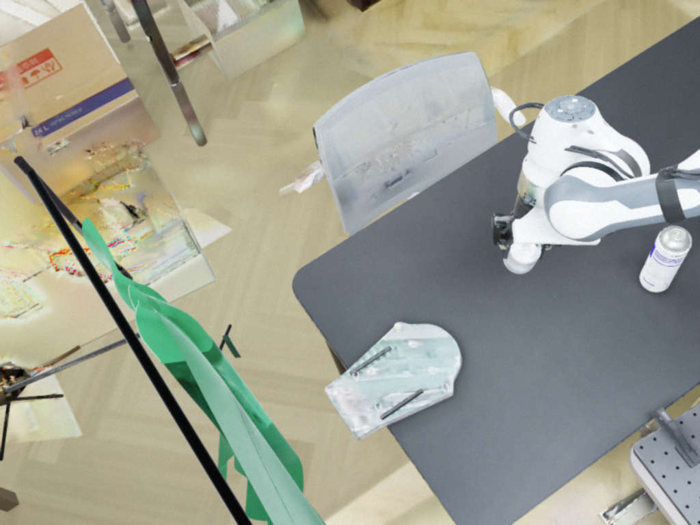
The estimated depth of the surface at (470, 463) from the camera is 1.35 meters.
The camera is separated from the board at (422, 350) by 1.45 meters.
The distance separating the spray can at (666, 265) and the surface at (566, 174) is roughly 0.48 meters.
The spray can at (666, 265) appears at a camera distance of 1.37 meters.
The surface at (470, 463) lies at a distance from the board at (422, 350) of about 0.24 meters.
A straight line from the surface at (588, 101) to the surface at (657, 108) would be 0.77 meters long.
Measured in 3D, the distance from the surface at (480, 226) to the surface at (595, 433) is 0.50 meters.
